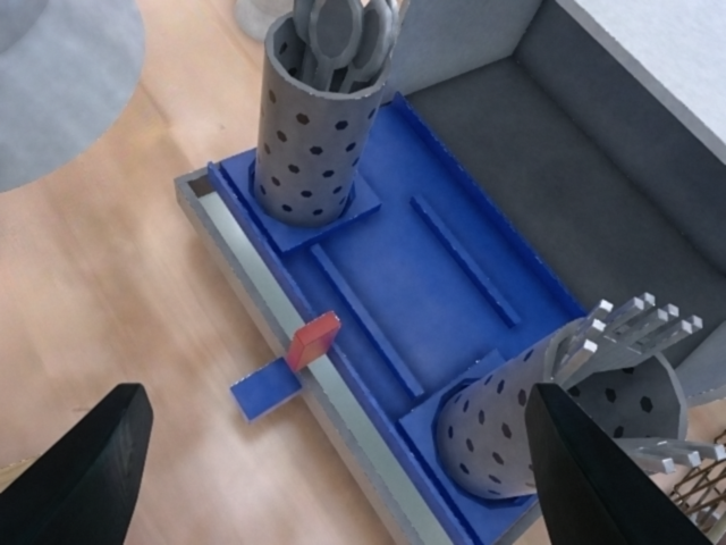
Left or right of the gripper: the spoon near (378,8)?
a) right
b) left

a)

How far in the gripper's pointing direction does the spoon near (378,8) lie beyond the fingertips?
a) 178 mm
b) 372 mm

a)

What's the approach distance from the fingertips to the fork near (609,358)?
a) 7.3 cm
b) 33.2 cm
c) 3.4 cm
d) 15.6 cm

a)

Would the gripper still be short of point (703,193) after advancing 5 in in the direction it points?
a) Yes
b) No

a)

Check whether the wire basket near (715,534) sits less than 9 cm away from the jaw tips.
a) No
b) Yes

a)

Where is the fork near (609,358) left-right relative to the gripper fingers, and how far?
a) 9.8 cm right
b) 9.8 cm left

a)

